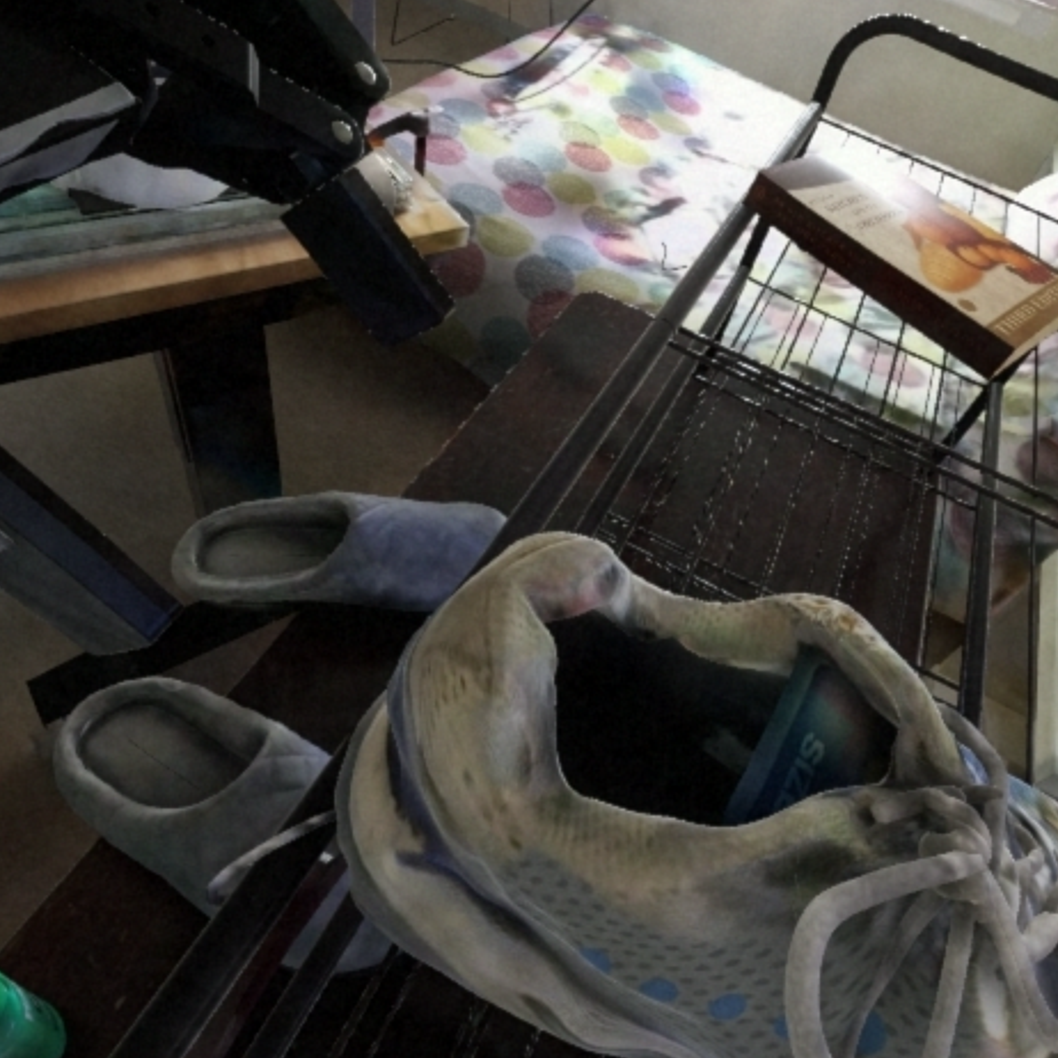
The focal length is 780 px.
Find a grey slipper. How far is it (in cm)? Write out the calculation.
Pixel: (326, 564)
Opposite edges: (335, 610), (341, 492)
Size in the image = sqrt((341 - 335)^2 + (610 - 492)^2) = 118 px
Real size ≈ 9.1 cm
Distance from the camera = focal length * real size / size in the image = 780 * 9.1 / 118 = 60.2 cm
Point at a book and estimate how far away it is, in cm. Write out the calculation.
Pixel: (946, 273)
Opposite edges: (771, 167), (1045, 338)
Size in the image = sqrt((1045 - 771)^2 + (338 - 167)^2) = 323 px
Real size ≈ 20.5 cm
Distance from the camera = focal length * real size / size in the image = 780 * 20.5 / 323 = 49.5 cm
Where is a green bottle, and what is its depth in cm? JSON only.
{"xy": [30, 1029], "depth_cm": 36.1}
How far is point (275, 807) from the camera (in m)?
0.429
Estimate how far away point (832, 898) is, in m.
0.121
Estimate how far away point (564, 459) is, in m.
0.336
